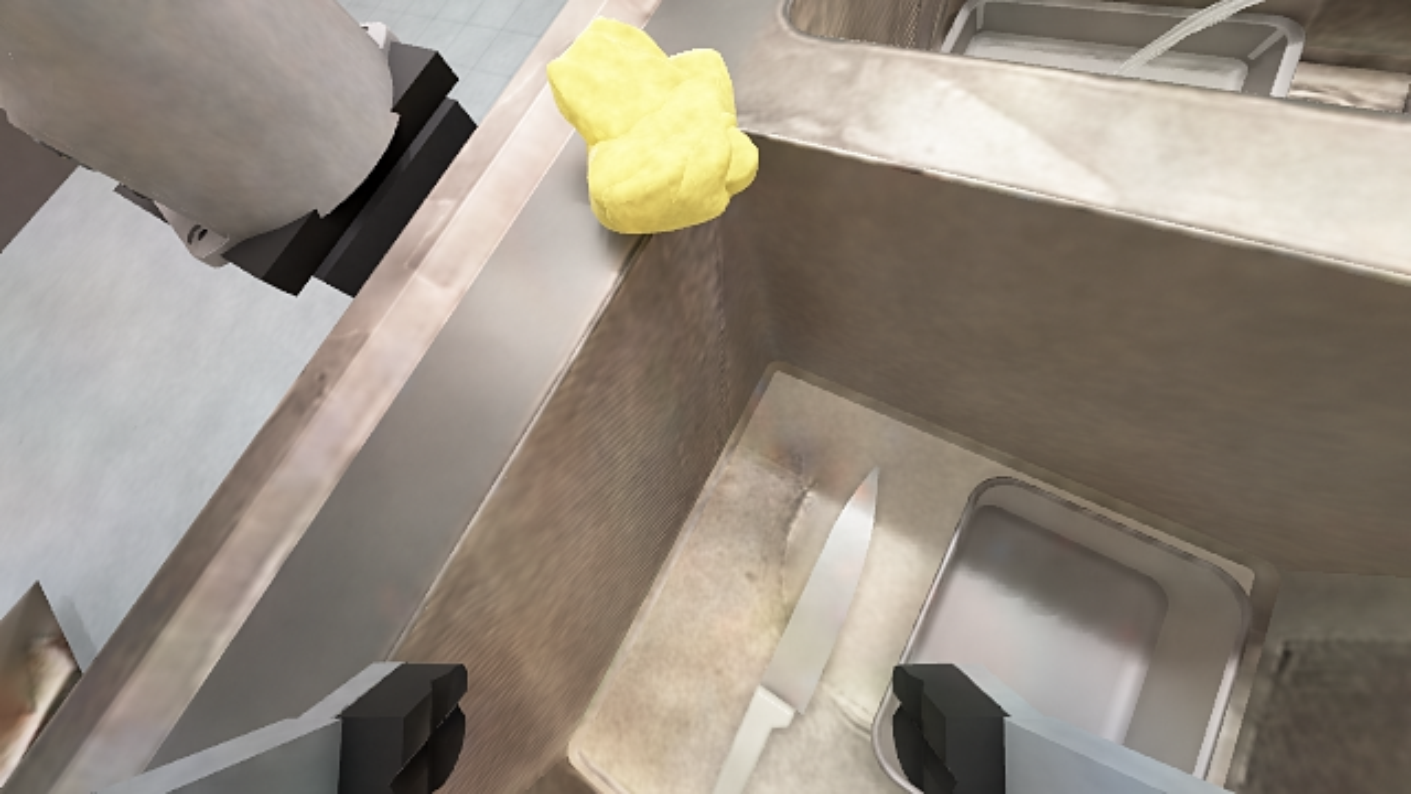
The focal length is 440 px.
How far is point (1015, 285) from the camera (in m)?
0.22
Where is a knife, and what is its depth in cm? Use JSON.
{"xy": [827, 578], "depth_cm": 40.6}
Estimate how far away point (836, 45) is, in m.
0.22
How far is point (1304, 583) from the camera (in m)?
0.32
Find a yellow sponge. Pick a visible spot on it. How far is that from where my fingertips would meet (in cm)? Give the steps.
Where the fingertips would meet: at (681, 698), depth ≈ 8.0 cm
Yellow sponge: at (642, 140), depth ≈ 17.9 cm
Forward = object depth - fingertip depth = 17.9 - 8.0 = 9.9 cm
Right of the fingertips ≈ -2.1 cm
Down from the fingertips ≈ -15.9 cm
Distance = √(forward² + right² + down²) = √(9.9² + (-2.1)² + (-15.9)²) = 18.8 cm
